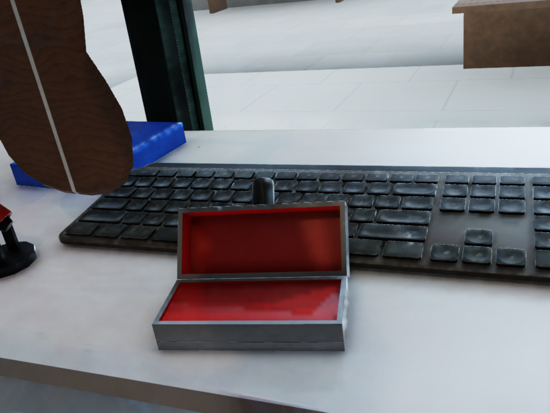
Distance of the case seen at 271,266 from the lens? 358 mm
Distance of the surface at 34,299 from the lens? 390 mm
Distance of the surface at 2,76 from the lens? 410 mm
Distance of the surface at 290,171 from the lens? 487 mm
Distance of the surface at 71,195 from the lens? 554 mm
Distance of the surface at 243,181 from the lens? 481 mm
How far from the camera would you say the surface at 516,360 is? 280 mm
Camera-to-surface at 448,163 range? 504 mm
